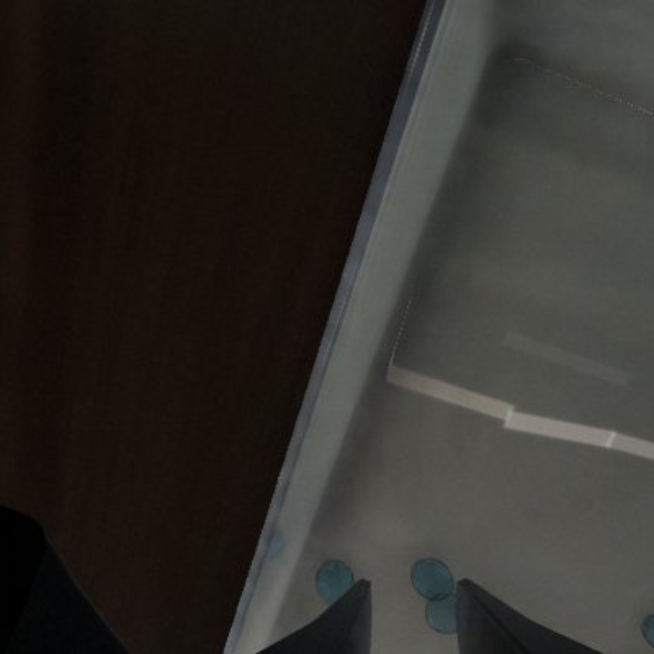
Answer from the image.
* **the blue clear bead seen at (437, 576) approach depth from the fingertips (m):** 0.005
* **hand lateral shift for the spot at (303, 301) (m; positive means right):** -0.023
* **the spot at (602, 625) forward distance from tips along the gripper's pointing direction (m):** 0.012
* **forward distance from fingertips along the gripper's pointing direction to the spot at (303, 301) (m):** 0.017
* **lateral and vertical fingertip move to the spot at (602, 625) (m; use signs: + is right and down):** 0.052, 0.028
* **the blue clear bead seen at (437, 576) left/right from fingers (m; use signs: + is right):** 0.006
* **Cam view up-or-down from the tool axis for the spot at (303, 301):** up
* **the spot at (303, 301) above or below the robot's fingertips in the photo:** above
